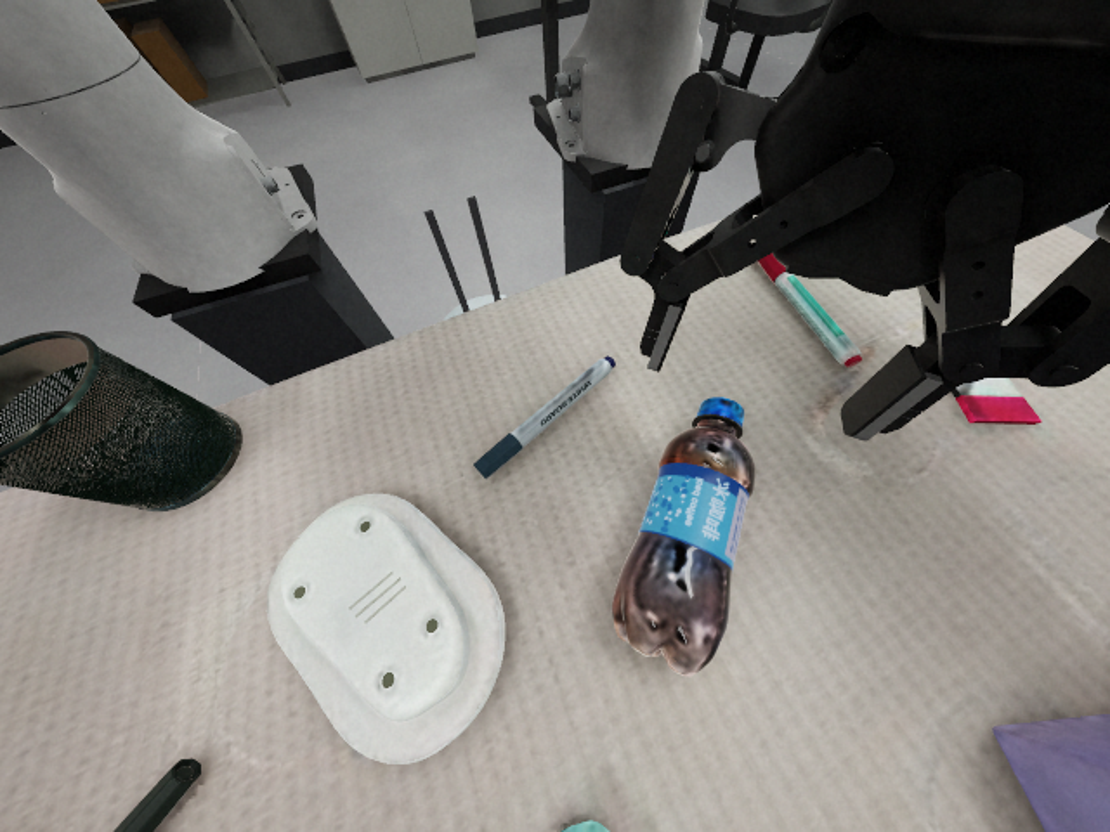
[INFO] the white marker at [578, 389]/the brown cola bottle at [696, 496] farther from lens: white marker
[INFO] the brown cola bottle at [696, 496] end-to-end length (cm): 14.2
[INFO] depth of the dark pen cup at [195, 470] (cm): 23.4
